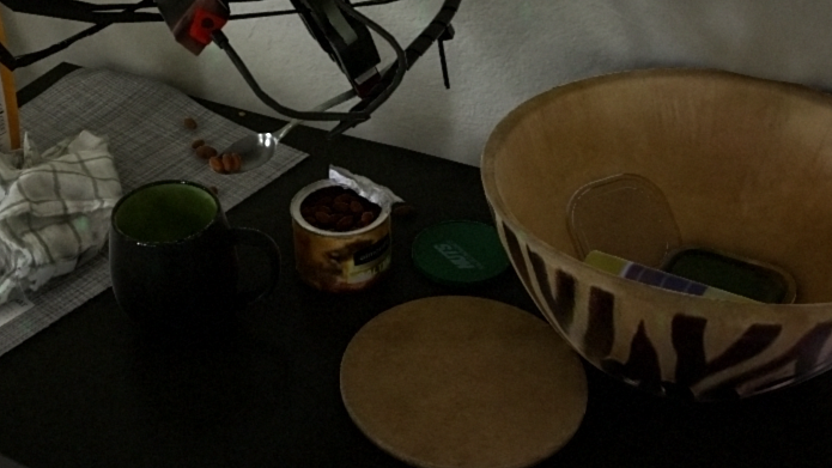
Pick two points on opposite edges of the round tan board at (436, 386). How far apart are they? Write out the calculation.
True span ~ 18.2 cm
Opposite edges: (339, 386), (587, 386)
Span in the image = 587 - 339 = 248 px
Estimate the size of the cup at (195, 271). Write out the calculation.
True span ~ 12.6 cm
Opposite edges: (148, 183), (222, 320)
Span in the image = sqrt((222 - 148)**2 + (320 - 183)**2) = 156 px
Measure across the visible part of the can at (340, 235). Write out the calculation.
True span ~ 10.7 cm
Opposite edges: (328, 292), (354, 174)
Span in the image = sqrt((354 - 328)**2 + (292 - 174)**2) = 121 px
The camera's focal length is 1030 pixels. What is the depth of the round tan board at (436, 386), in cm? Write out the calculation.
Depth = focal length * true span / span in the image = 1030 * 18.2 / 248 = 75.6 cm
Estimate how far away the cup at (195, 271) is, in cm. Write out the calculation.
Depth = focal length * true span / span in the image = 1030 * 12.6 / 156 = 83.2 cm
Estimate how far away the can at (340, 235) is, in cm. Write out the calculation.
Depth = focal length * true span / span in the image = 1030 * 10.7 / 121 = 91.1 cm
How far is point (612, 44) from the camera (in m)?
0.878
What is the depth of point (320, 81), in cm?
107.4
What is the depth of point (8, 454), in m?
0.750
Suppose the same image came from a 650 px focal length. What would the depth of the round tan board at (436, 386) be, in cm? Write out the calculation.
Depth = focal length * true span / span in the image = 650 * 18.2 / 248 = 47.7 cm
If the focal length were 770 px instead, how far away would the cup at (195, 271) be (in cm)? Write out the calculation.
Depth = focal length * true span / span in the image = 770 * 12.6 / 156 = 62.2 cm
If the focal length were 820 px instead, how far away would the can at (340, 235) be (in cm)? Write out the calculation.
Depth = focal length * true span / span in the image = 820 * 10.7 / 121 = 72.5 cm
